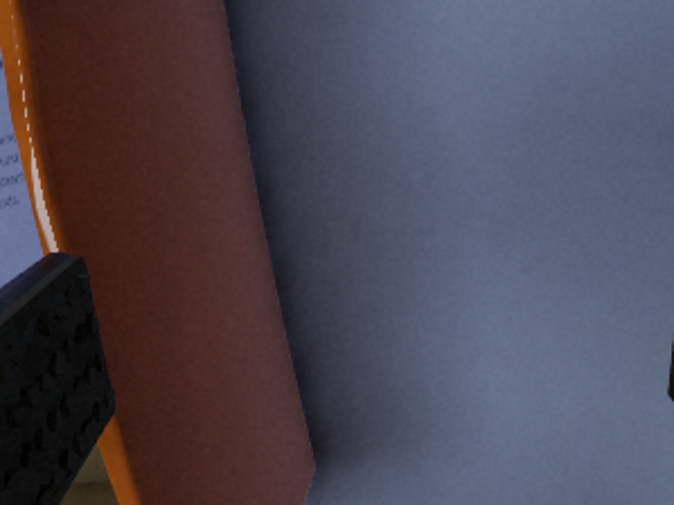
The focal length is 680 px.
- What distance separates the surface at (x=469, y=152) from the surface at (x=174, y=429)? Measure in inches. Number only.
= 6.0
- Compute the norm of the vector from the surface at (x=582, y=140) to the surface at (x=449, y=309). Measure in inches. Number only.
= 3.3
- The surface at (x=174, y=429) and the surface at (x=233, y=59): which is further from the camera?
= surface at (x=233, y=59)
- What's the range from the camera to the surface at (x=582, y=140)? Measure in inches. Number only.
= 9.5
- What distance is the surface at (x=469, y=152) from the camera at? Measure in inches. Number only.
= 9.7
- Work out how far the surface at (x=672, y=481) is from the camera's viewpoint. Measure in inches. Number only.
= 10.6
